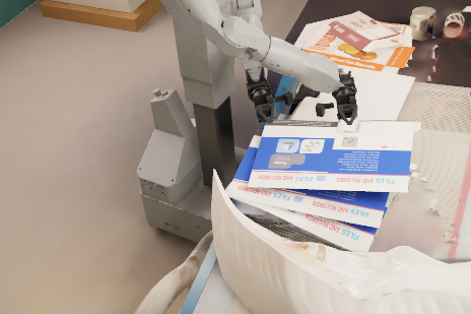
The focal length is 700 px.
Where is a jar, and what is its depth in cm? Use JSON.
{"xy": [417, 21], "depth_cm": 330.1}
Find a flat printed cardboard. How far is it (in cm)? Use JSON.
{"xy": [363, 236], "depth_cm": 211.7}
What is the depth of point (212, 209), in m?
2.177
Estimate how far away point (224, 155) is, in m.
3.090
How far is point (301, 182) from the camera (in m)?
2.178
